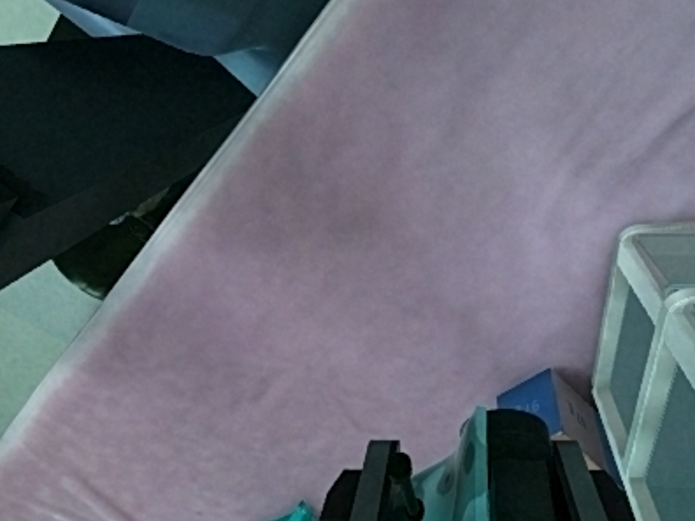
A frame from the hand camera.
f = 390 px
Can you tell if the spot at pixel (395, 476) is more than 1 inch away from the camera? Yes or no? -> Yes.
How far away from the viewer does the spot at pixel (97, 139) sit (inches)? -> Approx. 15.7 inches.
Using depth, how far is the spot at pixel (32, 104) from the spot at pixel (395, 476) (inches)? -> Approx. 17.0 inches.
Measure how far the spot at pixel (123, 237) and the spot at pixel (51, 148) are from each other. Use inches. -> Approx. 33.4 inches.
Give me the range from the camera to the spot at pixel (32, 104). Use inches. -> Approx. 14.9 inches.
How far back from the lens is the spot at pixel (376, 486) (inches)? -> Approx. 3.6 inches.
